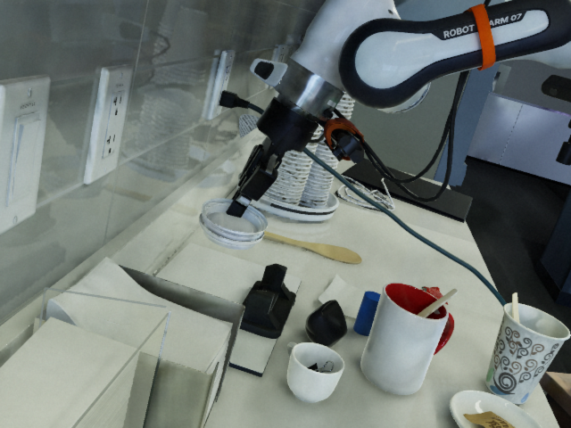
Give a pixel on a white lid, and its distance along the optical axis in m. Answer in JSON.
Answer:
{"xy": [231, 232], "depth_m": 0.789}

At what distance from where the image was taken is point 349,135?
2.606 ft

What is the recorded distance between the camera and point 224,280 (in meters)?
0.917

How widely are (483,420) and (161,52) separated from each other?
58.0cm

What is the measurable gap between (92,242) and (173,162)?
0.254 meters

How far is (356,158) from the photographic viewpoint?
80.1 centimetres

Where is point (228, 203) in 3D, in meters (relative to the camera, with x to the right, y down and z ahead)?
(-0.081, -0.015, 0.865)

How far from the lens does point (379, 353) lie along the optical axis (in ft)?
2.484

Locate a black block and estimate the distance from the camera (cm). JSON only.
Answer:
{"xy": [263, 301], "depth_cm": 79.1}

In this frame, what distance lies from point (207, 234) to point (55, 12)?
15.77 inches

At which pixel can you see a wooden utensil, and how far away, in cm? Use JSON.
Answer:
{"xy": [326, 250], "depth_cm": 115.4}

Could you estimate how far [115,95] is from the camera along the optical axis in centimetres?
58.4

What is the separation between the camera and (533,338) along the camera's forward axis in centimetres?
76.9

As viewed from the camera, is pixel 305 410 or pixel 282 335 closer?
pixel 305 410

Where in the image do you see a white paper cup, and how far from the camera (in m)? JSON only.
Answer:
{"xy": [533, 345], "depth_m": 0.772}

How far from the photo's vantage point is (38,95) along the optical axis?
445mm

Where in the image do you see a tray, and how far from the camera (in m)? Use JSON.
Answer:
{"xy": [286, 209], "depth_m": 1.259}

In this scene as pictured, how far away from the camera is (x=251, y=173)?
834 mm

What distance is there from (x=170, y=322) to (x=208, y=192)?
538 millimetres

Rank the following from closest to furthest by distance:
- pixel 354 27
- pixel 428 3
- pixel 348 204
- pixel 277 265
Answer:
pixel 354 27
pixel 277 265
pixel 348 204
pixel 428 3

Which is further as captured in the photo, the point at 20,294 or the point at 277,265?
the point at 277,265

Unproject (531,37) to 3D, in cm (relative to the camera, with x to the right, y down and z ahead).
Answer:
(26.4, -18.9, 65.0)
